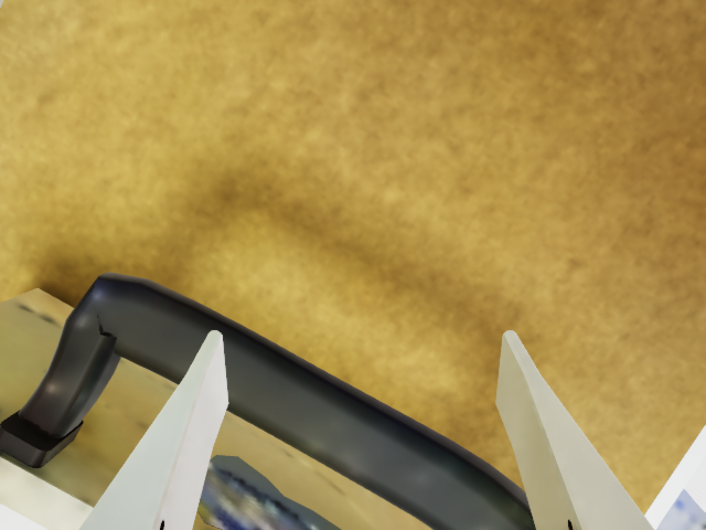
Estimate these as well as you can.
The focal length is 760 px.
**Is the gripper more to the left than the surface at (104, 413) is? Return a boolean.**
False

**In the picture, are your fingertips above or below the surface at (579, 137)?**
Below

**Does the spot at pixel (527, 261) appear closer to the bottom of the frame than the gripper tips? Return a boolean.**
False

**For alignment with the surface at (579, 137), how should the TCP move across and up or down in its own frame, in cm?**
12.5 cm right, 3.9 cm down

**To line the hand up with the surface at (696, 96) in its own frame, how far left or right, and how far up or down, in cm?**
18.8 cm right, 1.6 cm down

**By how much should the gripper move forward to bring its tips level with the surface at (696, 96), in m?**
0.284 m

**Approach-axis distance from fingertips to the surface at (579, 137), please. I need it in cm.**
28.0 cm

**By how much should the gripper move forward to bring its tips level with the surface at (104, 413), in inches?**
6.1 in

